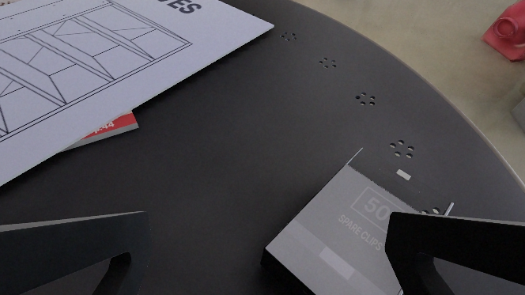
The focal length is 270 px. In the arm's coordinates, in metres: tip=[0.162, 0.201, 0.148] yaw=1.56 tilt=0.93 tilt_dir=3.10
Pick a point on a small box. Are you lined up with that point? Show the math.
Small box: at (338, 270)
Going straight down, the gripper lands at: (257, 276)
Offset right in the image ≈ 0.032 m
Offset up in the image ≈ -0.004 m
Image right, in the arm's axes = (cos(yaw), sin(yaw)) = (cos(1.56), sin(1.56)) = (0.011, 1.000)
Image up, in the arm's axes = (-sin(yaw), cos(yaw)) = (-1.000, 0.011)
Move = offset right × image right + offset up × image up = 0.032 × (0.011, 1.000) + (-0.004) × (-1.000, 0.011) = (0.004, 0.032) m
Target = tip + move = (0.162, 0.201) + (0.004, 0.032) = (0.166, 0.233) m
Length of the move = √(0.004² + 0.032²) = 0.032 m
Lined up (within 0.02 m)? 0.032 ≥ 0.02, so no
